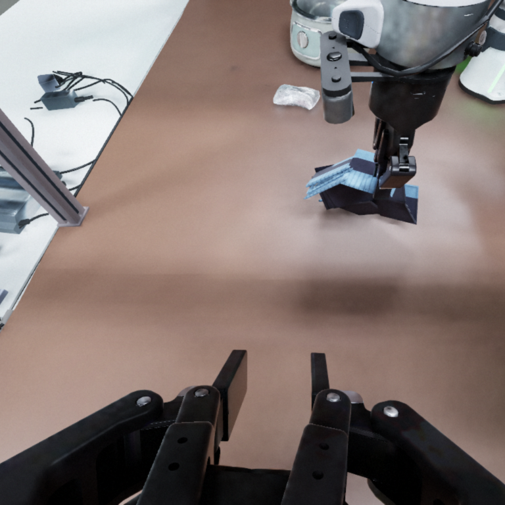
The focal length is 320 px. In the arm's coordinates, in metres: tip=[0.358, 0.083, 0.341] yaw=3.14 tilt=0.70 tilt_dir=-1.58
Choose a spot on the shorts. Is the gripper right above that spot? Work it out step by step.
Shorts: pixel (348, 184)
Where the gripper would land: (295, 432)
Gap right in the picture ≈ 0.068 m
Gap up in the picture ≈ 0.303 m
Picture right, in the arm's axes = (cos(yaw), sin(yaw)) = (cos(3.14), sin(3.14)) = (-1.000, 0.002)
Picture up, in the arm's axes = (-sin(yaw), cos(yaw)) = (-0.002, -1.000)
Move = gap right · picture right + gap up · picture up = 0.068 · (-1.000, 0.002) + 0.303 · (-0.002, -1.000) = (-0.069, -0.303) m
New position = tip + move = (0.358, 0.083) + (-0.069, -0.303) = (0.289, -0.220) m
Length of the move = √((-0.069)² + (-0.303)²) = 0.311 m
Lined up (within 0.02 m)? 0.311 ≥ 0.02, so no
